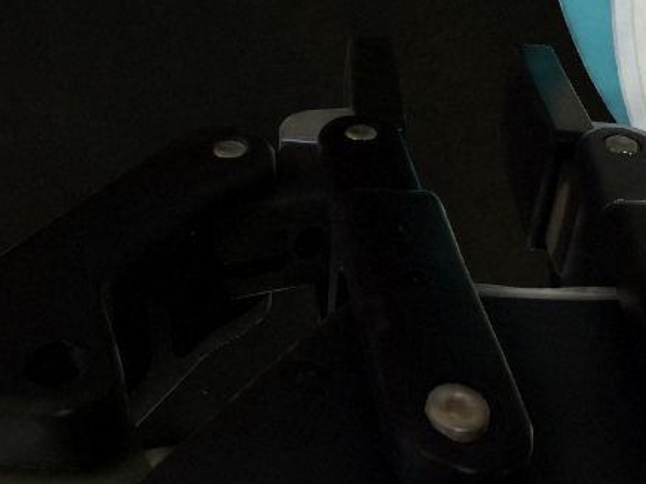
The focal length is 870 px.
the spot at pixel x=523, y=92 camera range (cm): 15.0
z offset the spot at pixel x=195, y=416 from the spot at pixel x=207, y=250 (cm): 33.9
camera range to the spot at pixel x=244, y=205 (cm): 11.5
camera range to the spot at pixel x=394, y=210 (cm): 9.7
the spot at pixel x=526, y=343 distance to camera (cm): 9.0
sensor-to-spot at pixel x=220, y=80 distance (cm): 35.2
